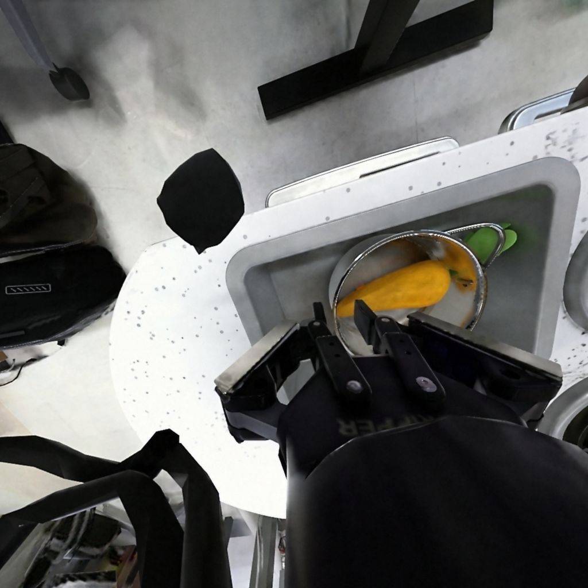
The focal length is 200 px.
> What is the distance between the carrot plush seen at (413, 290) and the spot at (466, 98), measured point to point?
30.0 in
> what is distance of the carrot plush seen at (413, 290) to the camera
7.2 in
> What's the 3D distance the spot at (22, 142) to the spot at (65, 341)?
29.0 in
